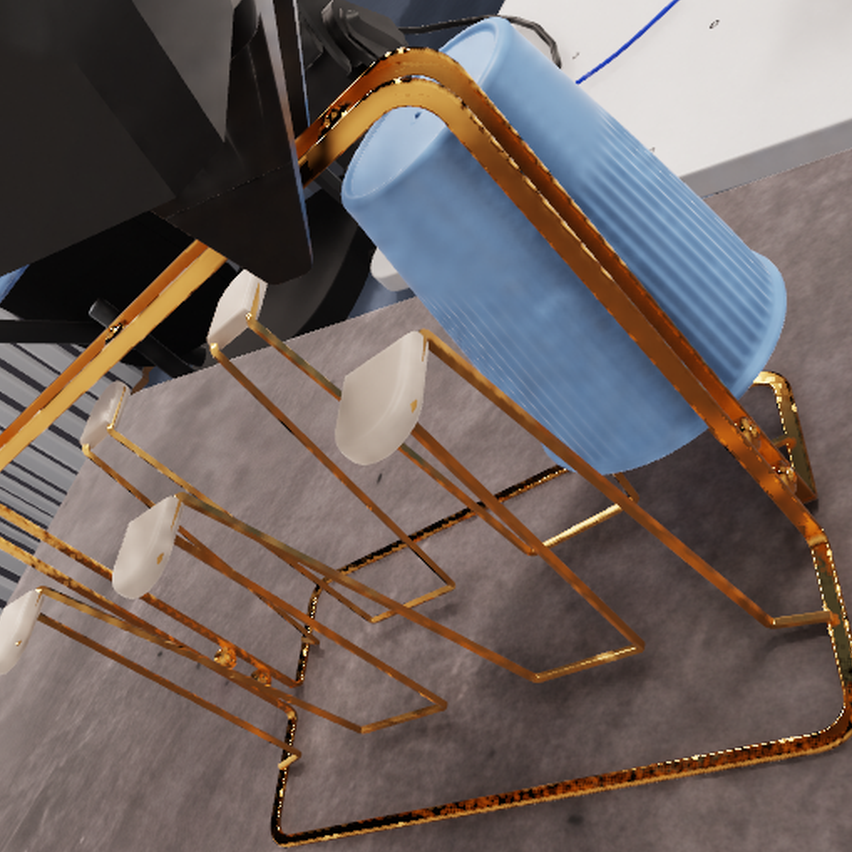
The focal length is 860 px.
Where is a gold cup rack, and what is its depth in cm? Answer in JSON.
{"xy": [395, 409], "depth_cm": 16.3}
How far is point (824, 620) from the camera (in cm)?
23.1
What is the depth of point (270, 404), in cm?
28.8
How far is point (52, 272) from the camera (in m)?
1.39
